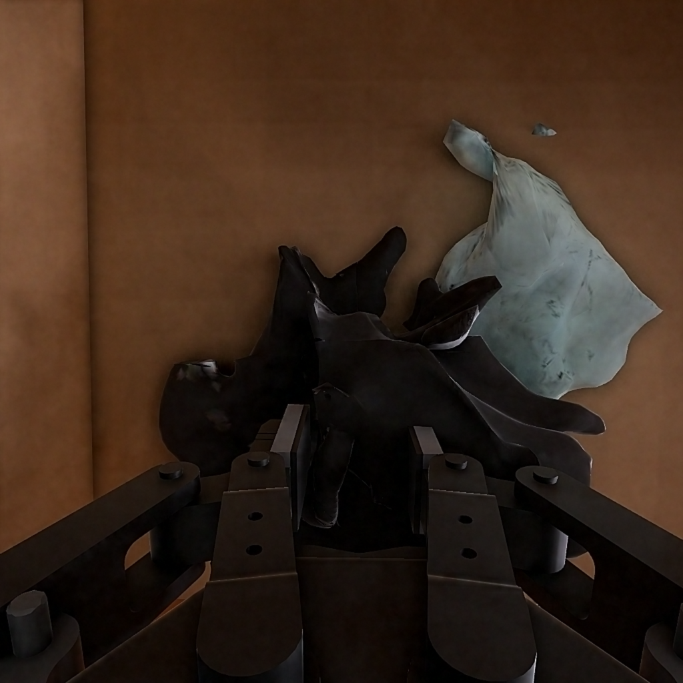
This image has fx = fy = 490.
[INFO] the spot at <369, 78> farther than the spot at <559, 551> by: 9.4 centimetres
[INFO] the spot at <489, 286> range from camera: 16.1 centimetres
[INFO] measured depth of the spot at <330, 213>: 20.4 centimetres
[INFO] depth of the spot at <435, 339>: 15.8 centimetres
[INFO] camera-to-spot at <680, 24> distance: 19.4 centimetres
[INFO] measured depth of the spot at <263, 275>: 20.6 centimetres
